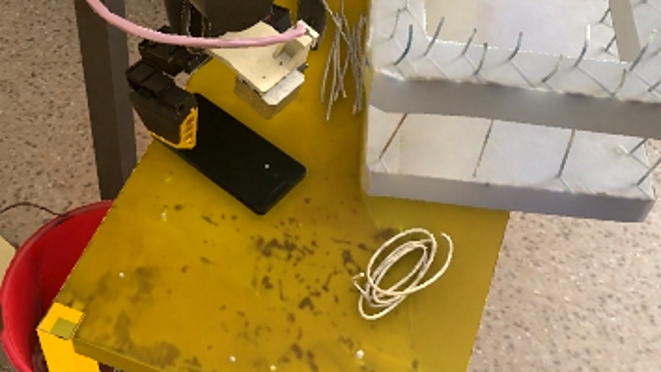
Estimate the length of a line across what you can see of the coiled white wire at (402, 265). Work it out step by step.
Physical size ~ 8.9 cm
Opposite edges: (360, 294), (447, 236)
Size in the image = sqrt((447 - 360)**2 + (294 - 236)**2) = 105 px
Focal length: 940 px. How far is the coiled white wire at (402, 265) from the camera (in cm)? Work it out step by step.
Depth = focal length * physical size / size in the image = 940 * 8.9 / 105 = 79.7 cm
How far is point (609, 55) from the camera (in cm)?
93.2
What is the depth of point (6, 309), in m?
1.057
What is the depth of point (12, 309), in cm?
108.0
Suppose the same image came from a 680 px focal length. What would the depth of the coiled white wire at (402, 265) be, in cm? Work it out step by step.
Depth = focal length * physical size / size in the image = 680 * 8.9 / 105 = 57.6 cm
